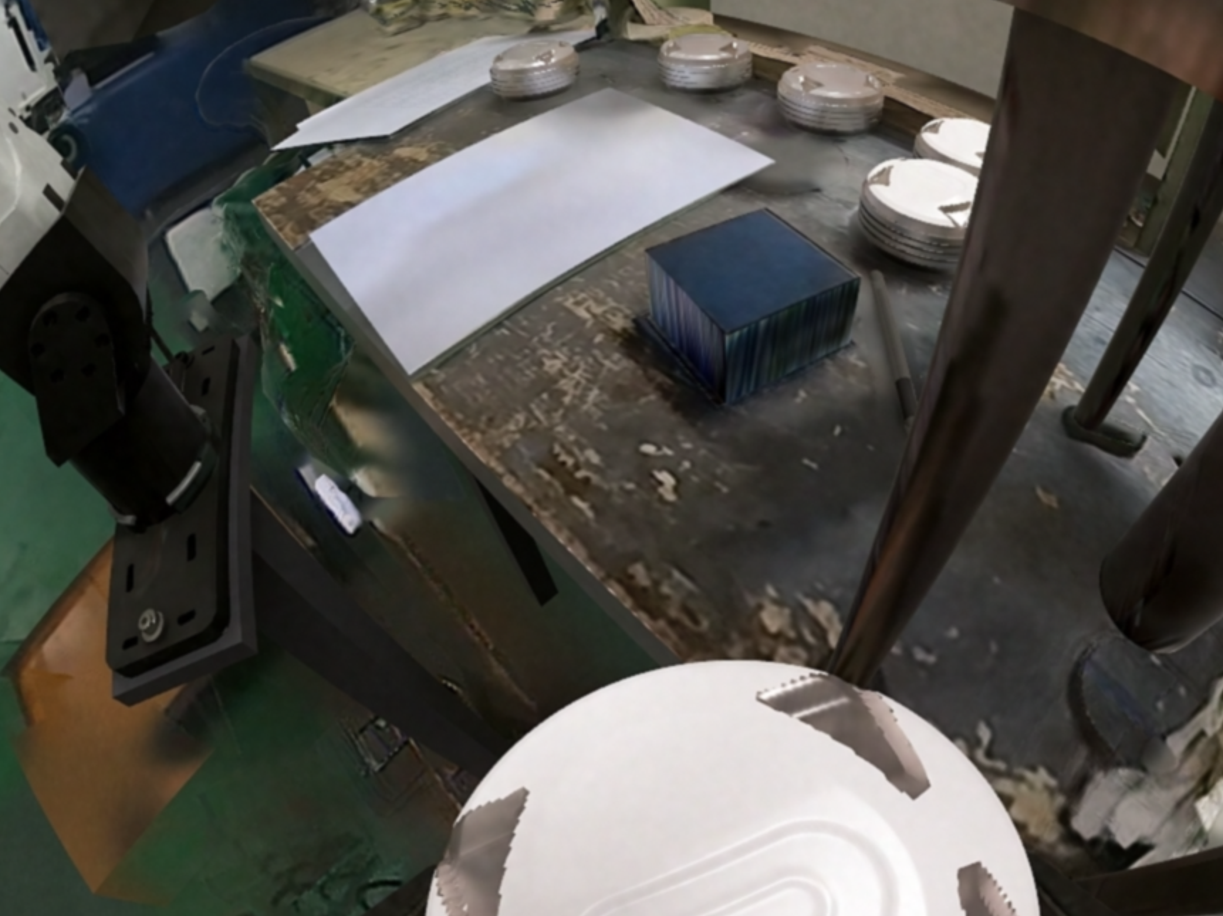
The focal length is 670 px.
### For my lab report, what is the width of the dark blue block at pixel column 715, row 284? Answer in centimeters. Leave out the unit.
8.5

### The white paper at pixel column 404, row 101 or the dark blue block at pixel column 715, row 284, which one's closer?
dark blue block

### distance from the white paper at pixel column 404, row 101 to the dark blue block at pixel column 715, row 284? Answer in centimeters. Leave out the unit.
52.2

